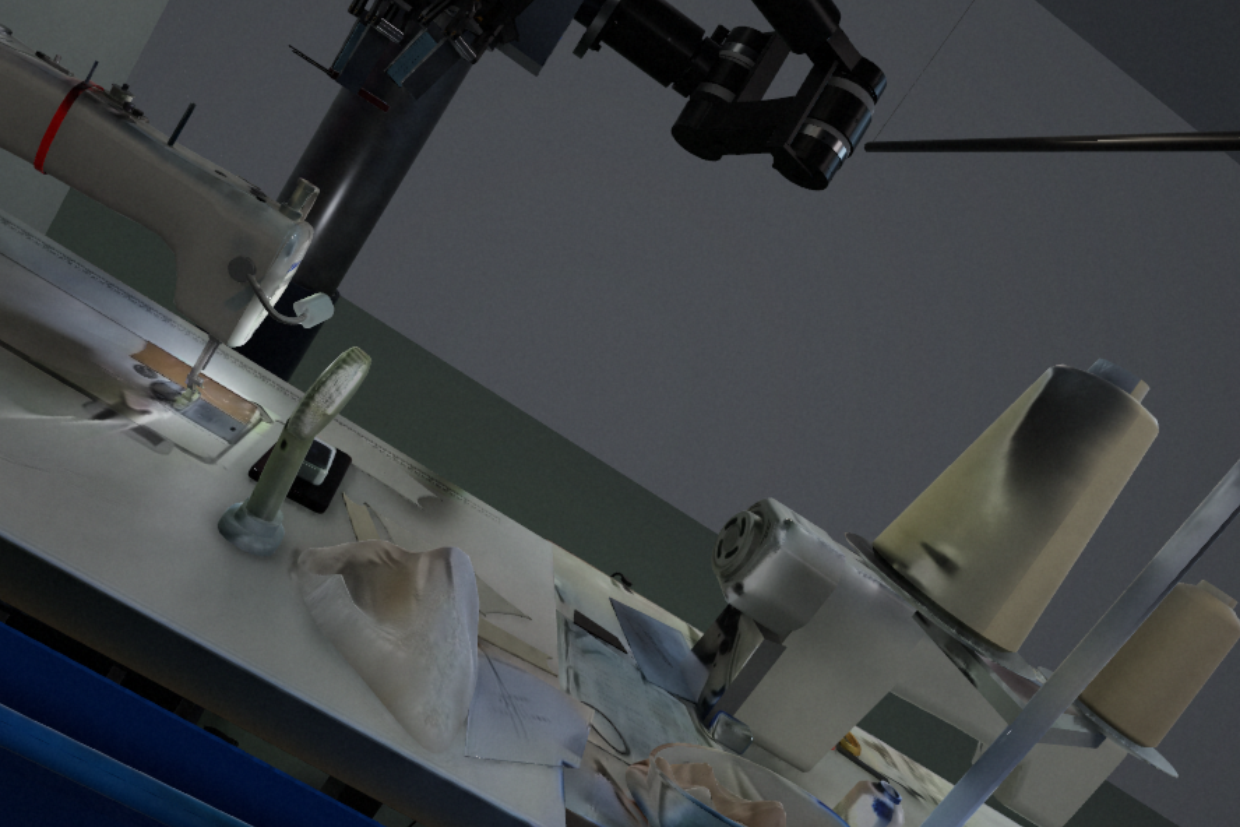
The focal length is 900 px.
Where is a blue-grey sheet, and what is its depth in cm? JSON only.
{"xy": [658, 647], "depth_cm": 111.6}
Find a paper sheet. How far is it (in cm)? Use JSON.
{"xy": [504, 689], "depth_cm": 77.2}
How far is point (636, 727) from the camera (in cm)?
89.6
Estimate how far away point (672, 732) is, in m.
0.93
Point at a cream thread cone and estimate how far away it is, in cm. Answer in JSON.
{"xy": [965, 534], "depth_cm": 67.9}
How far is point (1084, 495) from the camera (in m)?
0.66
